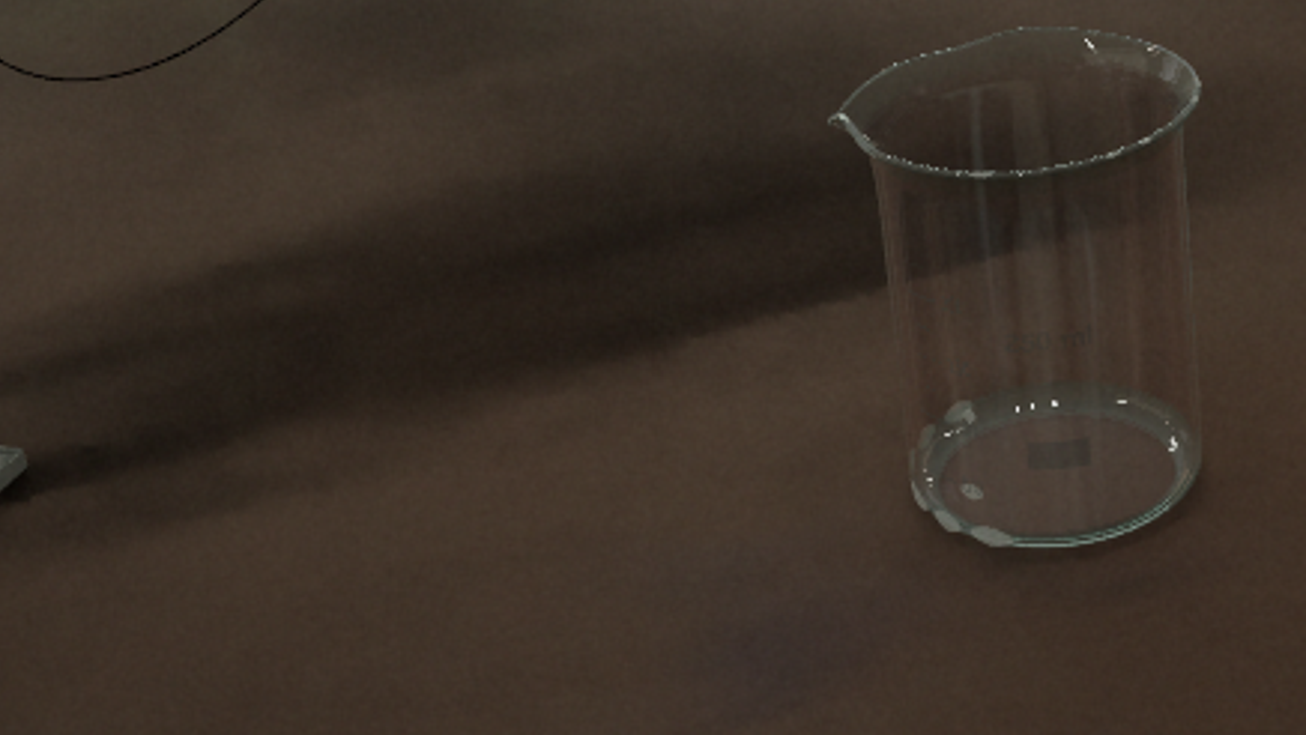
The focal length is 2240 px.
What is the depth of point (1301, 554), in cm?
49.0
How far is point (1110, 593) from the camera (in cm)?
48.6
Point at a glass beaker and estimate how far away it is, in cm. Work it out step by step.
Position in the image: (1080, 156)
Edges: (998, 32), (1114, 537)
Apparent size = √((1114 - 998)² + (537 - 32)²) = 518 px
Physical size ≈ 11.8 cm
Distance from the camera = focal length × physical size / apparent size = 2240 × 11.8 / 518 = 51.0 cm
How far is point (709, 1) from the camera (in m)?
0.85
